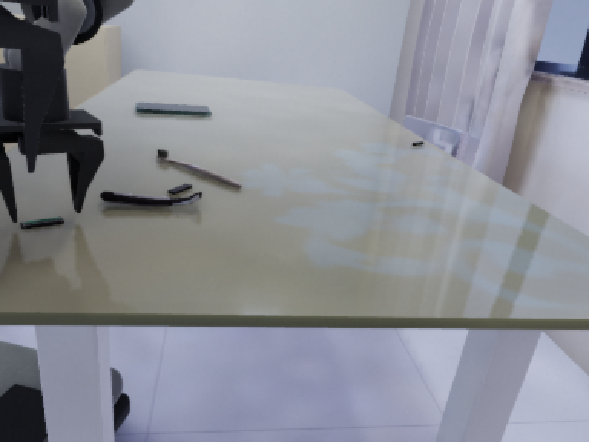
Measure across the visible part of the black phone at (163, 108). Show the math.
Physical span: about 16.5 cm
Edges: (135, 107), (209, 111)
Span in pixels = sqrt((209 - 135)^2 + (111 - 107)^2) = 74 px
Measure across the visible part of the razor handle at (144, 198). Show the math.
Physical span: about 10.8 cm
Edges: (101, 198), (197, 199)
Span in pixels = sqrt((197 - 101)^2 + (199 - 198)^2) = 96 px
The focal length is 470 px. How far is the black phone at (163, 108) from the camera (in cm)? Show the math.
Distance = focal length * physical span / span in pixels = 470 * 16.5 / 74 = 104.8 cm
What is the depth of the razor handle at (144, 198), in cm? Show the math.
Distance = focal length * physical span / span in pixels = 470 * 10.8 / 96 = 52.9 cm
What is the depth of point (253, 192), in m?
0.65
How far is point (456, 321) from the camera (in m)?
0.41
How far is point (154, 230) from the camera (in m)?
0.50
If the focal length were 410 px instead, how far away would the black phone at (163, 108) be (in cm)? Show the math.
Distance = focal length * physical span / span in pixels = 410 * 16.5 / 74 = 91.4 cm
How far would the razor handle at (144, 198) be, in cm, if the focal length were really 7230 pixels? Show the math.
Distance = focal length * physical span / span in pixels = 7230 * 10.8 / 96 = 813.4 cm
